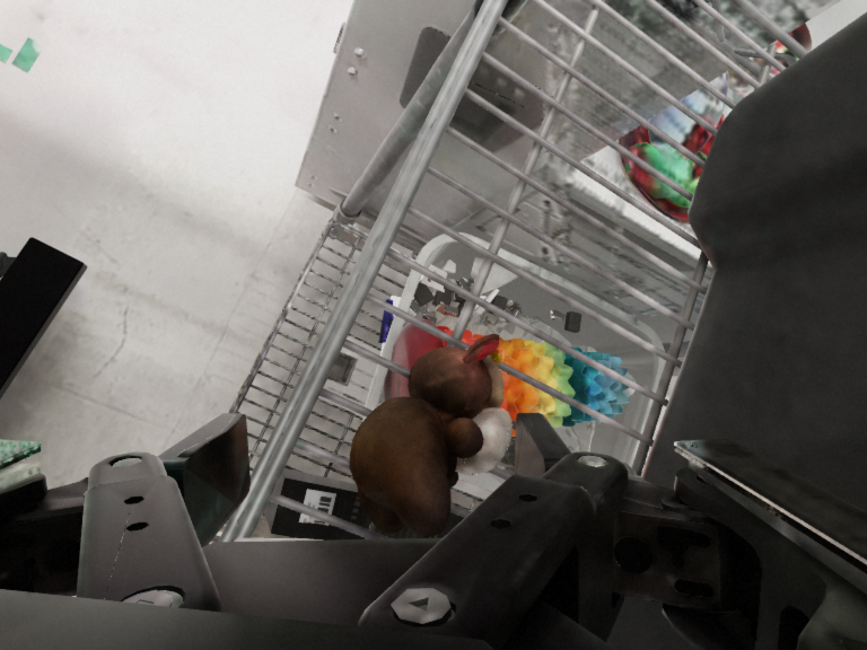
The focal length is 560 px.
Q: Side offset from my fingertips to the brown plush toy at (423, 450) (cm)? No need to be exact. Count right as positive.
A: +1
Q: Sideways, where's pixel (721, 376) compared to the fingertips (cm)? No need to be exact. Positive means right.
A: +13
Q: Operator here: in the gripper camera, should I jog up or down to aim at pixel (797, 363)?
A: up
Q: Robot self-check: advance 4 cm in gripper direction; still short of pixel (721, 376)? Answer yes or no.
A: yes
Q: what's the forward distance to pixel (797, 363) from the fingertips along the gripper's pointing direction
Give it in cm. No need to be exact.
A: 4
Q: Does reaching pixel (797, 363) mean moving the hand left or right?
A: right
Q: i need the depth for the brown plush toy at (423, 450)
Give it in cm. No need to be exact.
A: 17
